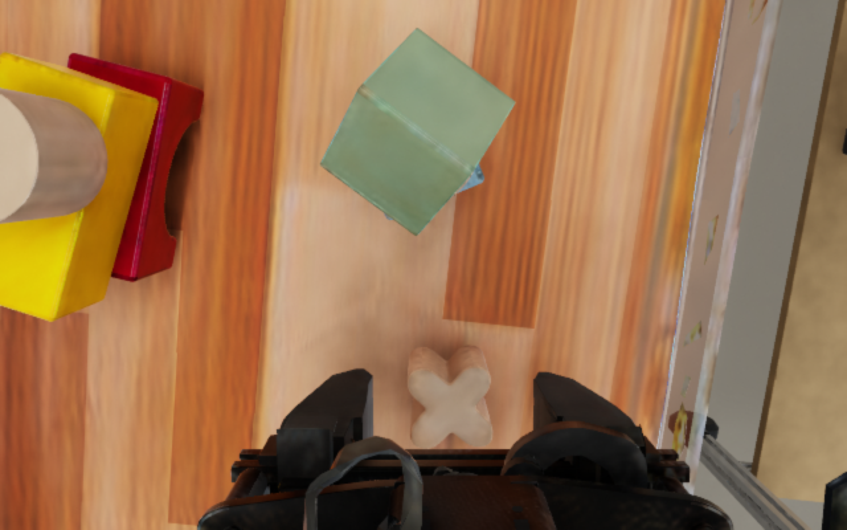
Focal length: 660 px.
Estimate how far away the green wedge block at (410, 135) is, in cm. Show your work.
True size: about 3.9 cm
Endpoints: (364, 198), (465, 63)
Size in the image = sqrt((465 - 364)^2 + (198 - 63)^2) = 169 px
Depth = focal length * true size / size in the image = 660 * 3.9 / 169 = 15.2 cm
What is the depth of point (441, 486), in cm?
12.4
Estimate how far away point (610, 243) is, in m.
0.222
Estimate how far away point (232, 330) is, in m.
0.226
